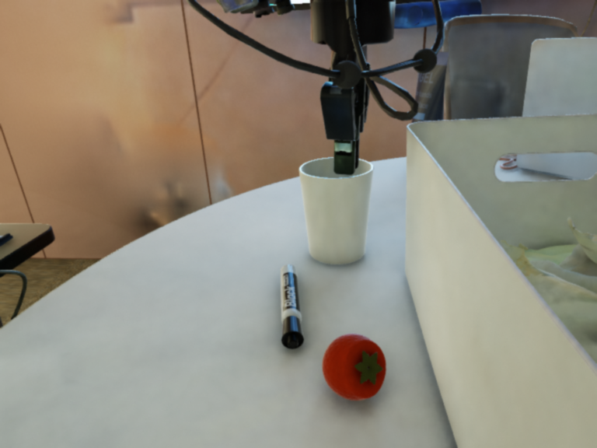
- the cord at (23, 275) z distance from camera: 48.3 centimeters
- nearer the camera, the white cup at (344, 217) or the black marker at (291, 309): the black marker
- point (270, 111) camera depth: 167.9 centimeters
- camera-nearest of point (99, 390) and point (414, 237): point (99, 390)
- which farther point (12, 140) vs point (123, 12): point (12, 140)
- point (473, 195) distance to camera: 43.5 centimeters
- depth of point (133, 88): 170.0 centimeters
